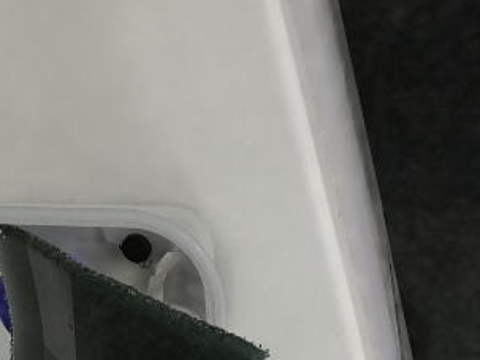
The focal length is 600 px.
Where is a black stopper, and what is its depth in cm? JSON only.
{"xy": [135, 249], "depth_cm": 20.5}
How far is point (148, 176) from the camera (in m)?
0.207
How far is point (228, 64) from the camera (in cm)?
18.7
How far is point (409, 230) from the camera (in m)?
1.100
